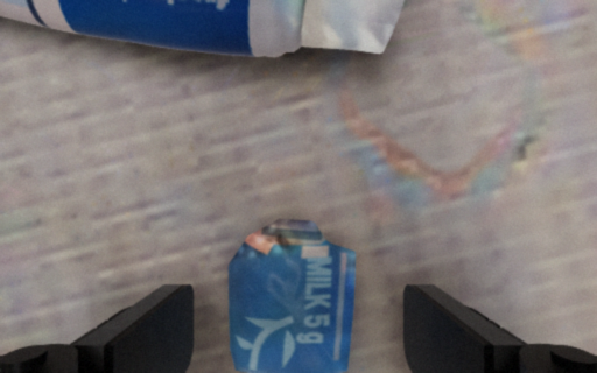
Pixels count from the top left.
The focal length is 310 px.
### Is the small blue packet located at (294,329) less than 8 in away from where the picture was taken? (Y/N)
Y

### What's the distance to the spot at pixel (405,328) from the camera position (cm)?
Along the camera's viewing axis, the spot at pixel (405,328) is 8.6 cm out.

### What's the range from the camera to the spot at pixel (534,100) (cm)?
From where the picture was taken, the spot at pixel (534,100) is about 10.1 cm away.

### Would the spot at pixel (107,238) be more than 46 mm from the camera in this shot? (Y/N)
Y

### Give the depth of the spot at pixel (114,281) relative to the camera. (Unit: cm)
The spot at pixel (114,281) is at a depth of 10.1 cm.

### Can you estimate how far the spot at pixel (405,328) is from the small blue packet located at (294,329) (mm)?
The estimated distance from the spot at pixel (405,328) to the small blue packet located at (294,329) is 31 mm.

